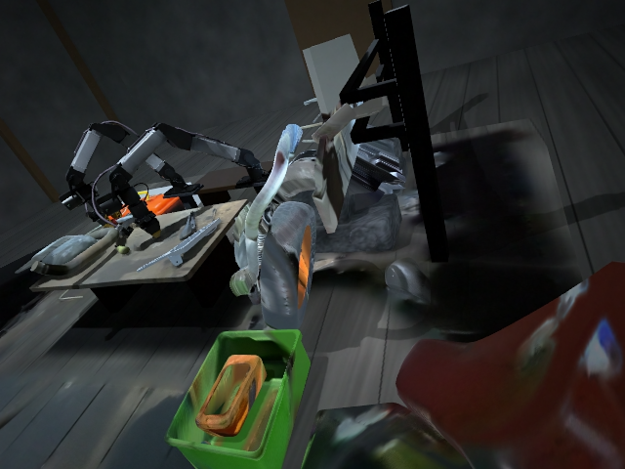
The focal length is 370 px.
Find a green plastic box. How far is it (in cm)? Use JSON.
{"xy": [271, 425], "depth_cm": 74.5}
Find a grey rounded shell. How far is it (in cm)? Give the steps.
Position in the image: (402, 275)
Edges: (385, 266), (431, 284)
Apparent size = sqrt((431 - 385)**2 + (284 - 266)**2) = 49 px
Real size ~ 15.8 cm
Depth = focal length * real size / apparent size = 370 * 15.8 / 49 = 119.3 cm
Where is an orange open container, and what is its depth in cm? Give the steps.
Position in the image: (238, 382)
Edges: (212, 385), (252, 405)
Apparent size = sqrt((252 - 212)**2 + (405 - 385)**2) = 45 px
Real size ~ 11.3 cm
Depth = focal length * real size / apparent size = 370 * 11.3 / 45 = 92.9 cm
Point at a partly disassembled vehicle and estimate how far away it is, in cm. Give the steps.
Position in the image: (269, 249)
Edges: (269, 326), (280, 137)
Apparent size = sqrt((280 - 269)**2 + (326 - 137)**2) = 189 px
Real size ~ 48.2 cm
Depth = focal length * real size / apparent size = 370 * 48.2 / 189 = 94.4 cm
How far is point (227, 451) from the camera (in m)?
0.72
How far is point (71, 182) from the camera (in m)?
1.49
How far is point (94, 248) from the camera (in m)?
1.32
